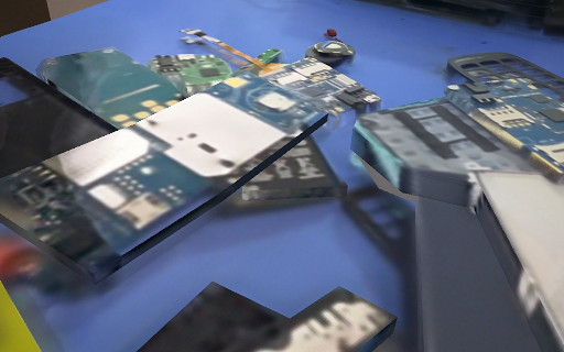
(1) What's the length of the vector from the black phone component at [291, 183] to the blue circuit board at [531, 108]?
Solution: 3.3 inches.
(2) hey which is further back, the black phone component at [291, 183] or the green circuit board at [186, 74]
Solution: The green circuit board.
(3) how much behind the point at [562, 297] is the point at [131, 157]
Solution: 1.9 inches.
